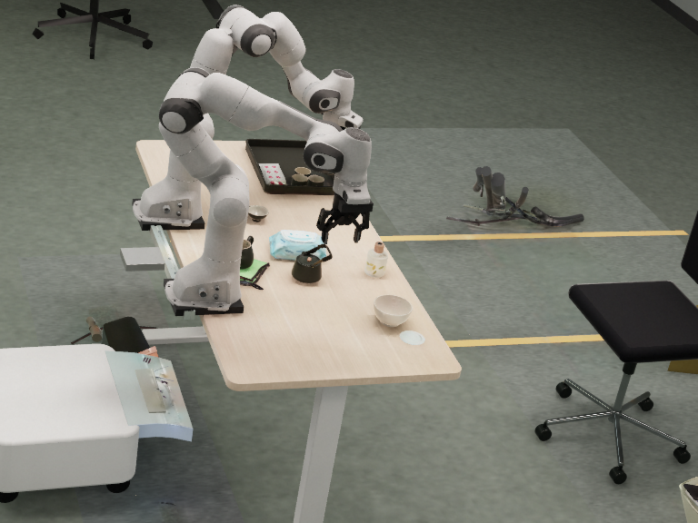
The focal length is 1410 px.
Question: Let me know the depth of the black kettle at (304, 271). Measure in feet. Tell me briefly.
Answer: Looks like 14.2 ft.

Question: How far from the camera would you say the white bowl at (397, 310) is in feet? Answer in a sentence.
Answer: I'd estimate 14.0 ft.

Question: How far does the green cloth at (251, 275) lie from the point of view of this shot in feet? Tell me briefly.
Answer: Maybe 14.2 ft.

